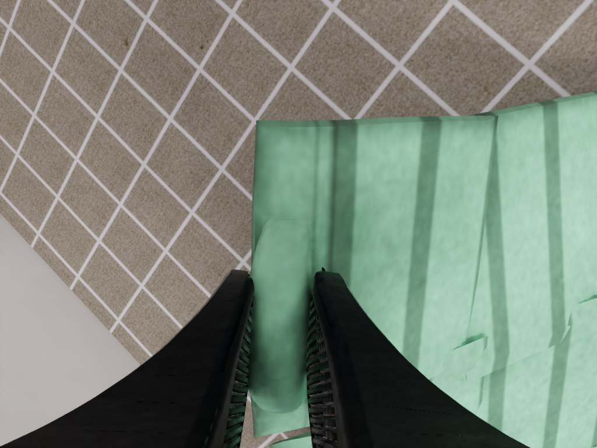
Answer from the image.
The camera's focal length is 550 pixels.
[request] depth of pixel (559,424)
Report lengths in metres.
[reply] The camera is 0.217 metres from pixel (559,424).
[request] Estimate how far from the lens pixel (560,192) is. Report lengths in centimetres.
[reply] Its depth is about 18.1 centimetres.
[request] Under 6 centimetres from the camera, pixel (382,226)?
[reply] no
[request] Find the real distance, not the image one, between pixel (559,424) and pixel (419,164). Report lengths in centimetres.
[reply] Approximately 13.7 centimetres.
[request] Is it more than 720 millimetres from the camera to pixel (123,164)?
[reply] no
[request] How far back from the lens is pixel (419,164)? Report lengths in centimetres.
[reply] 14.7 centimetres or so.
